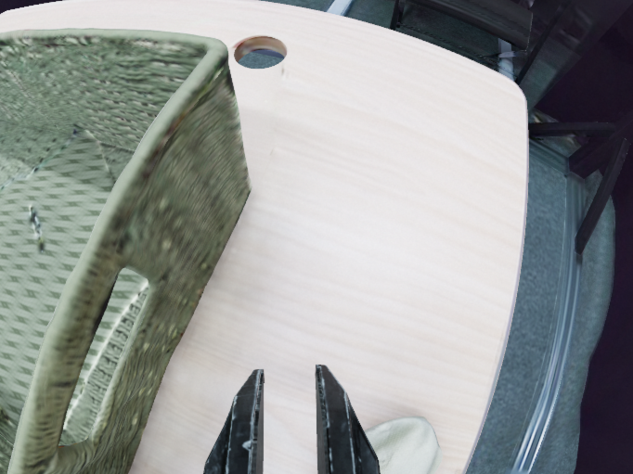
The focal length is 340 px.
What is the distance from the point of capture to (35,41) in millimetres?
123

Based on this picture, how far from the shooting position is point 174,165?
124mm

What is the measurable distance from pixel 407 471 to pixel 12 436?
27.4 centimetres

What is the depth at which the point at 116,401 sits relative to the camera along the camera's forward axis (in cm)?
12.0

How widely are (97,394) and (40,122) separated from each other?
240mm

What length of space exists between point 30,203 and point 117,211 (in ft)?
0.68

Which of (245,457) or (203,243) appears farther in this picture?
(203,243)

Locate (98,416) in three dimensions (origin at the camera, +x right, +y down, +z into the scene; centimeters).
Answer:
(-9.1, 7.5, 11.0)

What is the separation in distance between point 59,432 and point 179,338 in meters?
0.10

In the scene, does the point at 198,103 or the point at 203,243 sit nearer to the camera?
the point at 198,103

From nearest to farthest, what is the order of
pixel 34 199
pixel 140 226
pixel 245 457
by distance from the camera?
pixel 245 457, pixel 140 226, pixel 34 199

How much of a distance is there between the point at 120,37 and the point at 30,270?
18.5cm

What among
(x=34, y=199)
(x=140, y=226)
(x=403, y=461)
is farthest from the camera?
(x=34, y=199)

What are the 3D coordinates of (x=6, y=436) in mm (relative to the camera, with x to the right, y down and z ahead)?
(-225, 143, 146)

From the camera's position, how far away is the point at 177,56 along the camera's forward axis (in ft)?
0.41

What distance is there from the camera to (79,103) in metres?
0.18

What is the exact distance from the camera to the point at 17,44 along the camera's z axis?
128 millimetres

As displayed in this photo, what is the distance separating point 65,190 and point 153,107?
119 mm

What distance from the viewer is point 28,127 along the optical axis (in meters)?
0.23

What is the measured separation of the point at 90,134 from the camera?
0.742 feet

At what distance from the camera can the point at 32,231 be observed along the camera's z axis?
202 mm

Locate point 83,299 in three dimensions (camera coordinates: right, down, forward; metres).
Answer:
(-0.070, 0.018, 0.086)

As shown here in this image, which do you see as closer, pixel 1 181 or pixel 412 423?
pixel 412 423
